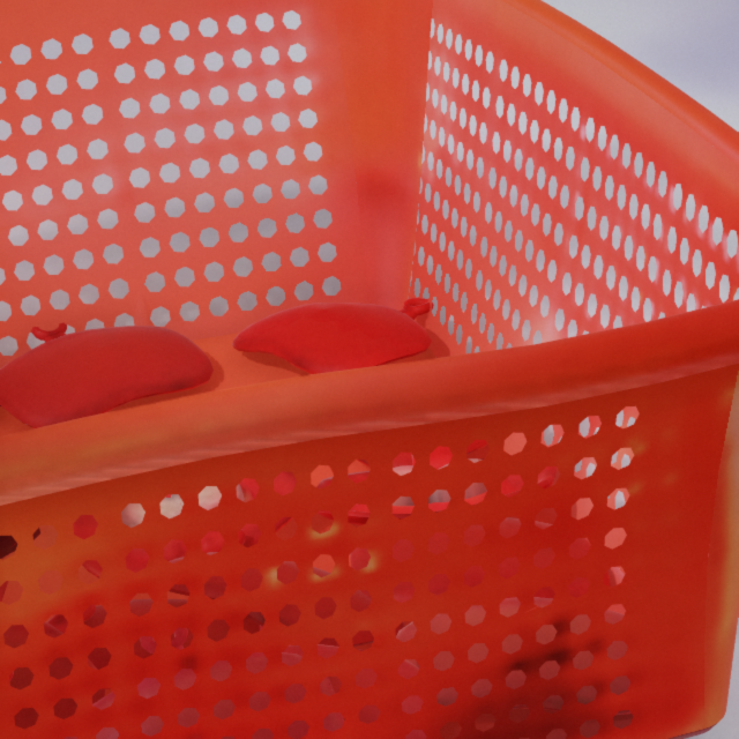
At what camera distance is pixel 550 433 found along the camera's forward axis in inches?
27.48

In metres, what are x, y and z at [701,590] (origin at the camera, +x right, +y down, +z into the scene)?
(0.062, 0.041, 0.546)

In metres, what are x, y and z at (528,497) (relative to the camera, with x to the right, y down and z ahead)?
(0.028, 0.022, 0.519)

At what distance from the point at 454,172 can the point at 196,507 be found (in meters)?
0.238

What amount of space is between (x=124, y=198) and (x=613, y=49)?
15.7 centimetres

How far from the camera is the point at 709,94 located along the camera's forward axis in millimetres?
884

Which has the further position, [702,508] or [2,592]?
[2,592]

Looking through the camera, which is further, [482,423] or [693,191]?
[693,191]

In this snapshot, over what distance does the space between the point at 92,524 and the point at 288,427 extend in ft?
0.551

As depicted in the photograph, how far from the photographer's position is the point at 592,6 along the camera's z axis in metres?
0.967

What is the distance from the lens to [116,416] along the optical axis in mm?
479

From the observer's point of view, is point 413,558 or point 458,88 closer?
point 413,558

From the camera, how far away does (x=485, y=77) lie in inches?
27.44

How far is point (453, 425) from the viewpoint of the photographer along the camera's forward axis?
505 millimetres

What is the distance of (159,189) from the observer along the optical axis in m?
0.741

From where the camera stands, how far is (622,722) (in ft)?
1.881

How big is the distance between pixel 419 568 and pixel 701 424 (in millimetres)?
56

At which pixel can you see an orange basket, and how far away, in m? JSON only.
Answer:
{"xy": [290, 405], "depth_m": 0.485}
